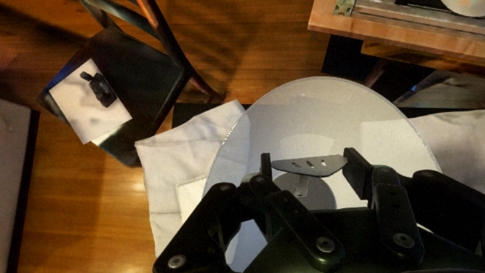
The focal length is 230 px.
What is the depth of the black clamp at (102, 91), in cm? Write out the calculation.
Actual size ≈ 13.6 cm
Opposite edges: (89, 74), (111, 103)
Size in the image = √((111 - 89)² + (103 - 74)²) = 36 px
Depth = focal length × actual size / size in the image = 230 × 13.6 / 36 = 86.9 cm
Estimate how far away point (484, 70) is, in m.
0.51
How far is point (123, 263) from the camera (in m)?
1.27
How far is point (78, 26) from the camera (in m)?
1.45
